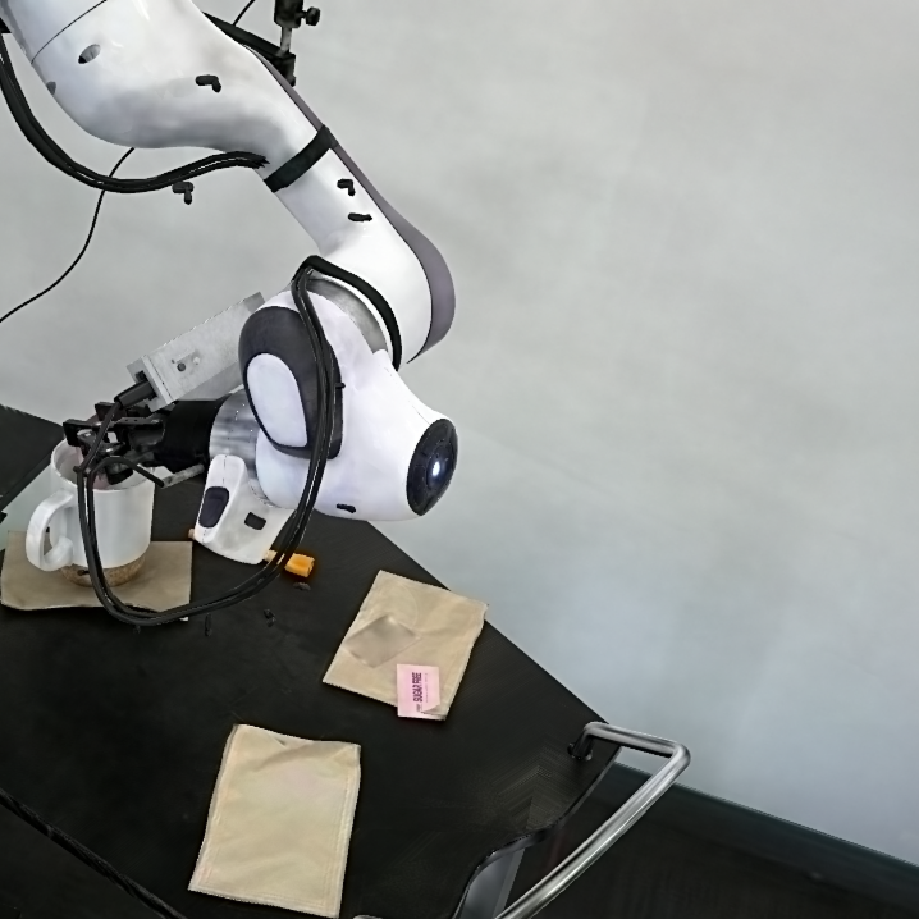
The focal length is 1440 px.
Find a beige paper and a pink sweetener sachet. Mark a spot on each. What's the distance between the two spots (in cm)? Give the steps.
Beige paper: pixel (273, 850), depth ≈ 105.2 cm
Pink sweetener sachet: pixel (412, 682), depth ≈ 121.1 cm
Offset across the image ≈ 14.8 cm
Depth offset = 121.1 − 105.2 = 15.9 cm
Distance = √(offset across the image² + depth offset²) = √(14.8² + 15.9²) = 21.7 cm
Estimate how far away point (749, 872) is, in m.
2.40
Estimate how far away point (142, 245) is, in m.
2.15
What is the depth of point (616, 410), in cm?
204.8
